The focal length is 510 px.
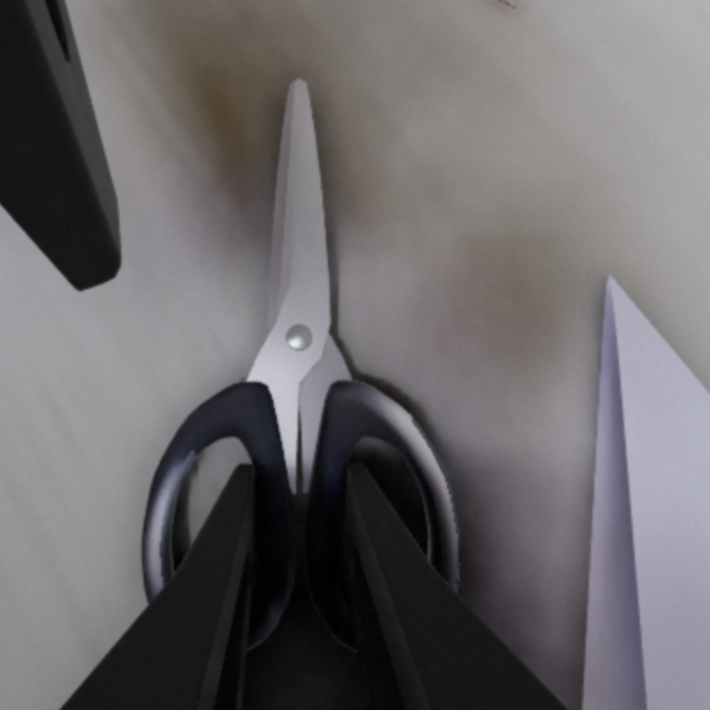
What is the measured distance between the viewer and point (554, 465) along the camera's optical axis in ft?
0.412

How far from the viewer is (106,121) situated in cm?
11.9

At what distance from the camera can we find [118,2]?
0.122 metres

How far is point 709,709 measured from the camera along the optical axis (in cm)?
10.8

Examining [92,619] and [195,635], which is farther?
[92,619]

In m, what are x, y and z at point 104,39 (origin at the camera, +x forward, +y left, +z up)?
(0.121, 0.069, 0.087)

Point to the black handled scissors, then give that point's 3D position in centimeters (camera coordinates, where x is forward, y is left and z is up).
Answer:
(332,407), at (11.0, 0.6, -1.0)

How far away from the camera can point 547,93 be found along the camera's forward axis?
136mm

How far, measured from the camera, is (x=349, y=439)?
11.0cm

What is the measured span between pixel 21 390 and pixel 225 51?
10.1 centimetres

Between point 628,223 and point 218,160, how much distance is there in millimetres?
105

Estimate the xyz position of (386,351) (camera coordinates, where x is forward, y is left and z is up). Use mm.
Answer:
(123, -6, 2)

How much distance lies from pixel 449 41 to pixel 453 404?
0.098 meters

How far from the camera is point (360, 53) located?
130 millimetres

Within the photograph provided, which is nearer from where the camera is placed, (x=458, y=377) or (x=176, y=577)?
(x=176, y=577)

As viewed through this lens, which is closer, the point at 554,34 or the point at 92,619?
the point at 92,619

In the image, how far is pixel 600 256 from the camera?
0.436 feet

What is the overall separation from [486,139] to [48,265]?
0.380ft
